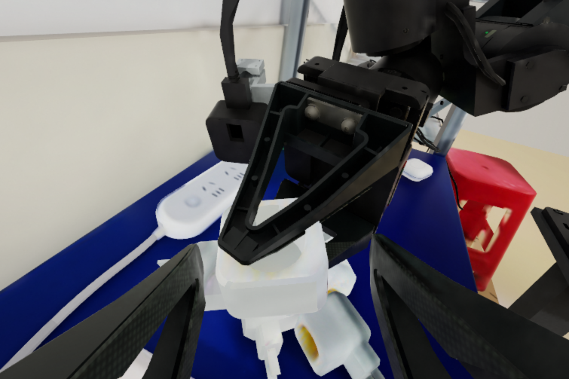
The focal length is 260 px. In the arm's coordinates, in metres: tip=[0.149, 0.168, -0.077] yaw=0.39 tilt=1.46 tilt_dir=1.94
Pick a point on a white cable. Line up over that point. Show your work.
White cable: pixel (104, 277)
Going straight down, the gripper lands at: (278, 282)
Offset right in the image ≈ -0.137 m
Offset up in the image ≈ 0.084 m
Image right, in the arm's axes = (cos(yaw), sin(yaw)) = (cos(0.39), sin(0.39)) = (0.925, 0.380)
Image up, in the arm's axes = (-sin(yaw), cos(yaw)) = (-0.380, 0.925)
Move = offset right × image right + offset up × image up = -0.137 × (0.925, 0.380) + 0.084 × (-0.380, 0.925) = (-0.159, 0.026) m
Goal = tip + move = (0.149, 0.168) + (-0.159, 0.026) = (-0.010, 0.194) m
Distance to move = √((-0.159)² + 0.026²) = 0.161 m
Already lined up (within 0.02 m)? 0.161 ≥ 0.02, so no
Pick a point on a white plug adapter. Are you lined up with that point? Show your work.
White plug adapter: pixel (347, 337)
Going straight down, the gripper lands at: (278, 282)
Offset right in the image ≈ 0.066 m
Offset up in the image ≈ 0.030 m (measured parallel to the ground, though from here the point appears below the landing spot)
Image right, in the arm's axes = (cos(yaw), sin(yaw)) = (cos(0.39), sin(0.39)) = (0.925, 0.380)
Image up, in the arm's axes = (-sin(yaw), cos(yaw)) = (-0.380, 0.925)
Move = offset right × image right + offset up × image up = 0.066 × (0.925, 0.380) + 0.030 × (-0.380, 0.925) = (0.050, 0.053) m
Goal = tip + move = (0.149, 0.168) + (0.050, 0.053) = (0.199, 0.221) m
Distance to move = √(0.050² + 0.053²) = 0.073 m
Lined up (within 0.02 m)? 0.073 ≥ 0.02, so no
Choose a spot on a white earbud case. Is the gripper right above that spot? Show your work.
White earbud case: pixel (419, 168)
Going straight down, the gripper lands at: (278, 282)
Offset right in the image ≈ 0.269 m
Offset up in the image ≈ 0.311 m
Image right, in the arm's axes = (cos(yaw), sin(yaw)) = (cos(0.39), sin(0.39)) = (0.925, 0.380)
Image up, in the arm's axes = (-sin(yaw), cos(yaw)) = (-0.380, 0.925)
Move = offset right × image right + offset up × image up = 0.269 × (0.925, 0.380) + 0.311 × (-0.380, 0.925) = (0.131, 0.390) m
Goal = tip + move = (0.149, 0.168) + (0.131, 0.390) = (0.280, 0.558) m
Distance to move = √(0.131² + 0.390²) = 0.411 m
Lined up (within 0.02 m)? 0.411 ≥ 0.02, so no
